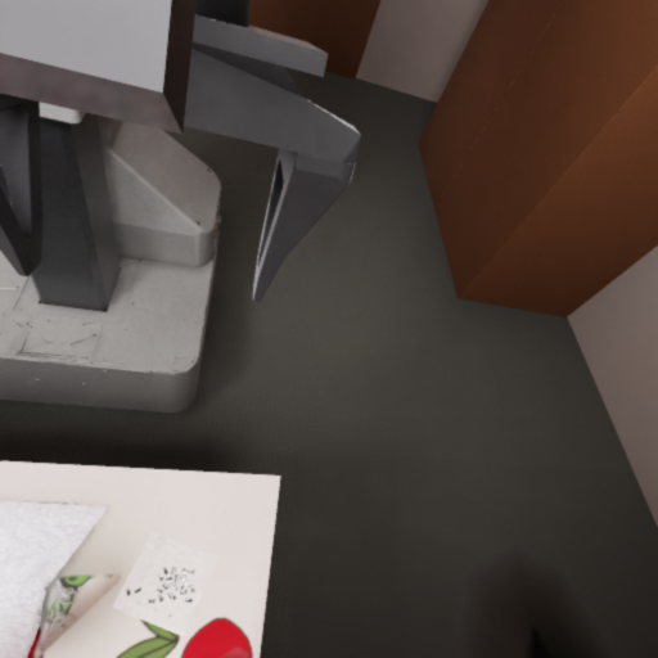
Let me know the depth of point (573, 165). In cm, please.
111.1 centimetres
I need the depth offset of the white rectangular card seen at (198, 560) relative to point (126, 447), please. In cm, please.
-70.4 centimetres
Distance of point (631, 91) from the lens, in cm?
96.8 centimetres
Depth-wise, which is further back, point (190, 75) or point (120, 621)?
Point (120, 621)
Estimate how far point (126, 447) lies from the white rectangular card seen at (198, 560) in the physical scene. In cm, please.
80.9 centimetres
